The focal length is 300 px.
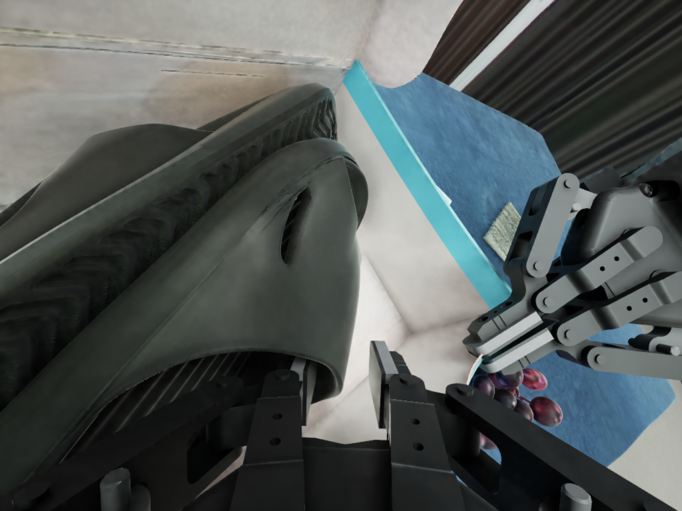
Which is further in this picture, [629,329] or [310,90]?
[629,329]

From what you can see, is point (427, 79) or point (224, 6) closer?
point (224, 6)

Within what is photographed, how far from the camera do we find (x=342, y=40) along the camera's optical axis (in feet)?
0.606

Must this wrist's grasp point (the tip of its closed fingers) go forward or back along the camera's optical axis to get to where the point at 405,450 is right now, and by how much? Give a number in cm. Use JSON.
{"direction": "back", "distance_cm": 7.9}

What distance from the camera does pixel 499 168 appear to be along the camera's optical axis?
0.513 metres

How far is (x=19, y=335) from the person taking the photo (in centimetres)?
8.2

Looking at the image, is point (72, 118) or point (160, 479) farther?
point (72, 118)

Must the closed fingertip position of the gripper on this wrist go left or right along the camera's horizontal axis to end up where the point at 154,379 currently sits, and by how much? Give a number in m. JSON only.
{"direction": "left", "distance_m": 0.070}

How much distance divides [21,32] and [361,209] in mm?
187

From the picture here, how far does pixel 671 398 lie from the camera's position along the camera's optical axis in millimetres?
517

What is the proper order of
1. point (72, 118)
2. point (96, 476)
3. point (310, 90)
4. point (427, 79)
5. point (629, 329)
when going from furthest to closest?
point (629, 329) > point (427, 79) > point (310, 90) > point (72, 118) > point (96, 476)

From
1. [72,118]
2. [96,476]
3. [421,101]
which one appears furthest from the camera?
[421,101]

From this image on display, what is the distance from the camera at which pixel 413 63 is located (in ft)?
0.633

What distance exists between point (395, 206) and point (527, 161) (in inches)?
20.22

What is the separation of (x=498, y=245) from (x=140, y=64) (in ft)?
1.320

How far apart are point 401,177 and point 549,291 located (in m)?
0.113

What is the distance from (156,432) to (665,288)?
0.722ft

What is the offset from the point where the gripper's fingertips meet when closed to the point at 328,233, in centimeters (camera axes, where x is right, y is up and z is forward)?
(-0.7, 6.3, 0.6)

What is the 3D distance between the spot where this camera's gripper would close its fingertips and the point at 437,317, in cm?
11.9

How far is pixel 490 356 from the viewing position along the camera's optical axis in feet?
0.525

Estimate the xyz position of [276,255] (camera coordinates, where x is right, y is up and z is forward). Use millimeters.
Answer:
(-26, 0, 123)

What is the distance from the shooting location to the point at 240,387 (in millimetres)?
99

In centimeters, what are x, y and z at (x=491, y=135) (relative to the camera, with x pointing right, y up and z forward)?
(27.3, 21.9, 55.0)

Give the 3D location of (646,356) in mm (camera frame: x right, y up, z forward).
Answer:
(155, -51, 153)

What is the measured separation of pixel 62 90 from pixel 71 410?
12.2 centimetres

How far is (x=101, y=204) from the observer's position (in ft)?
0.303

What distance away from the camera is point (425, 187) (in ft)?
0.660
